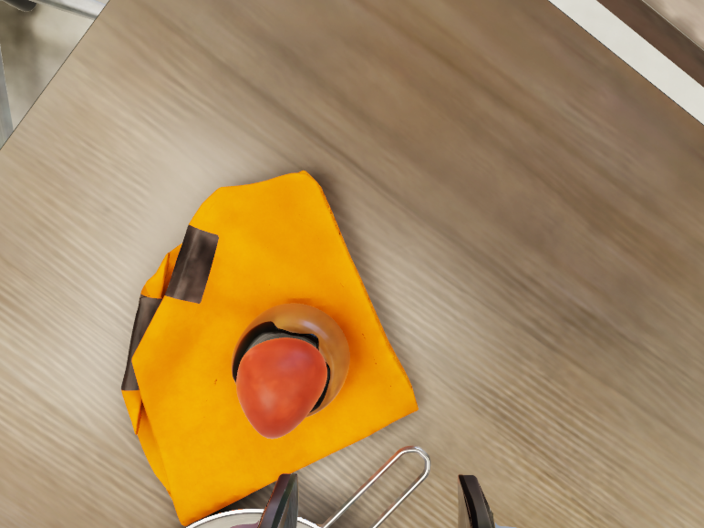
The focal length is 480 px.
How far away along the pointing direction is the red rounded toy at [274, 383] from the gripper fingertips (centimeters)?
2.5

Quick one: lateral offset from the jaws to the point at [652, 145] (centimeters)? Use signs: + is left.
-16.1

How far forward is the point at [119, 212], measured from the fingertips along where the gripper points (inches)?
3.8

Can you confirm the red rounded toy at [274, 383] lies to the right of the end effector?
No

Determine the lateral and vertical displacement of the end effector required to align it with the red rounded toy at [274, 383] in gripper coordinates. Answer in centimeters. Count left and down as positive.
4.5, -3.3

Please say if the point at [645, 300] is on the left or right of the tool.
right

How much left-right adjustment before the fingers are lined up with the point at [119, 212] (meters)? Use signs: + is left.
0.152

